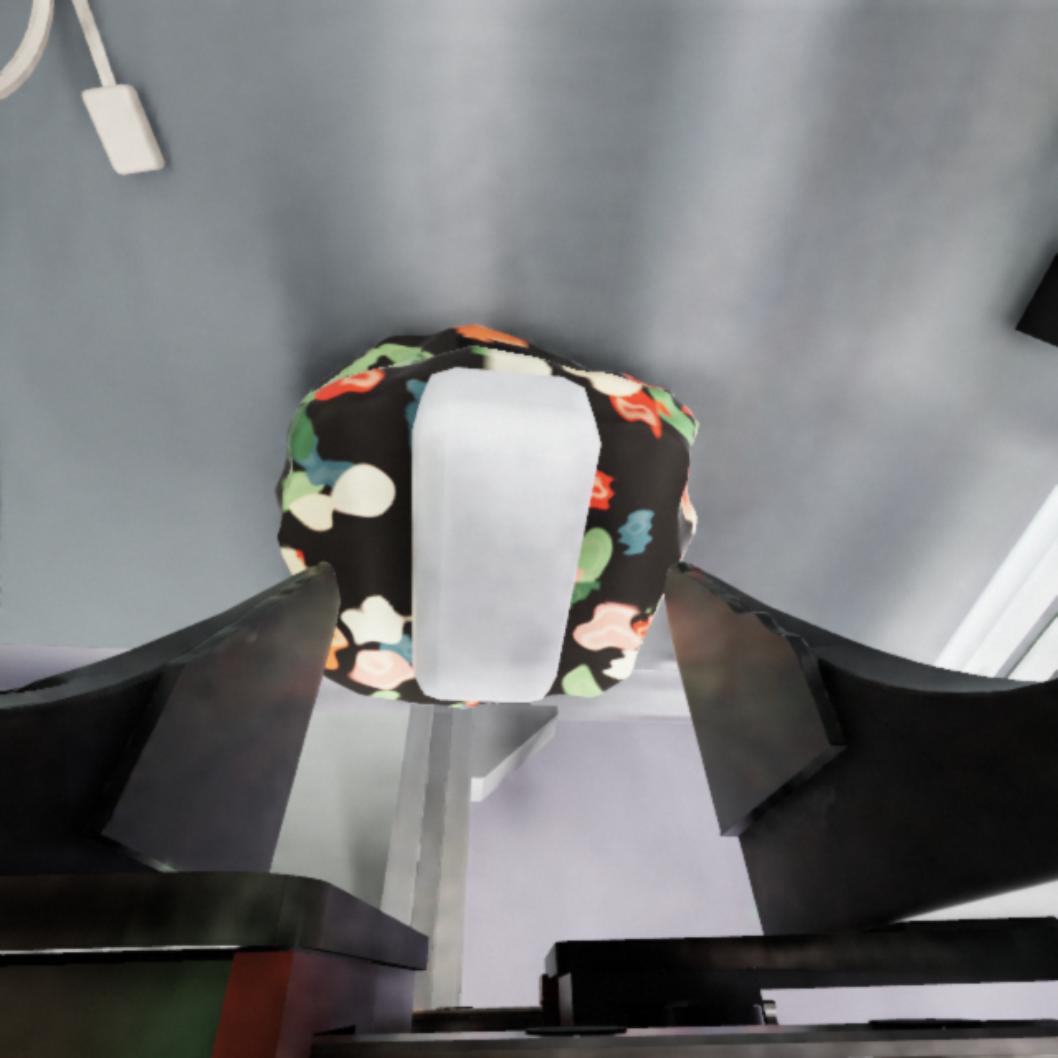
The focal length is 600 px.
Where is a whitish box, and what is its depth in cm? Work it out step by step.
Position in the image: (481, 607)
Opposite edges: (413, 532), (583, 538)
Size in pixels = √((583 - 413)² + (538 - 532)²) = 170 px
Physical size ≈ 3.8 cm
Depth = focal length × physical size / size in pixels = 600 × 3.8 / 170 = 13.4 cm
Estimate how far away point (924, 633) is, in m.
0.275
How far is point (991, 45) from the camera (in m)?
0.154
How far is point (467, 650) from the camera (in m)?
0.152
